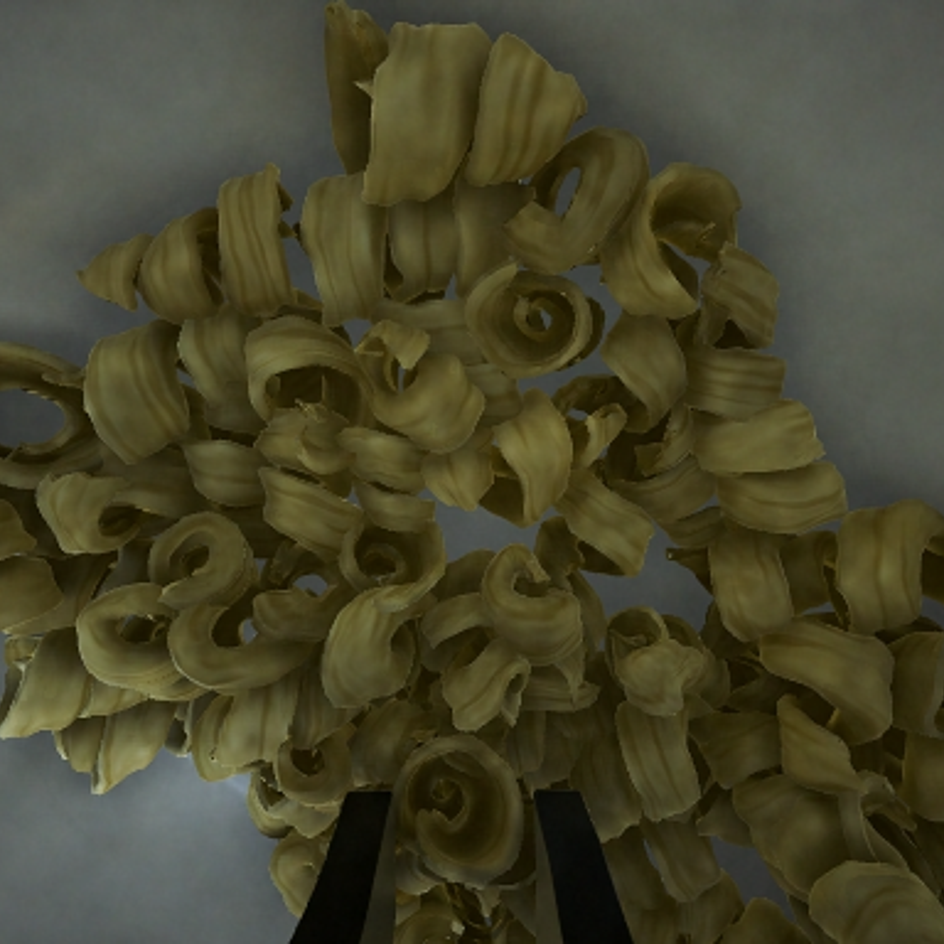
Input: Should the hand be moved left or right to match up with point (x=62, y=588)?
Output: left
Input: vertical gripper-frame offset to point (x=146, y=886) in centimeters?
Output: down 2.4
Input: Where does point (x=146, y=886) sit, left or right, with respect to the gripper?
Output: left
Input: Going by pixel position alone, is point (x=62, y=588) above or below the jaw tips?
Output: Above.
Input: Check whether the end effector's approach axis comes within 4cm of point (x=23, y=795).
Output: No.
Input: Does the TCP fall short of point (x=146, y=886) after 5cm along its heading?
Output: No.
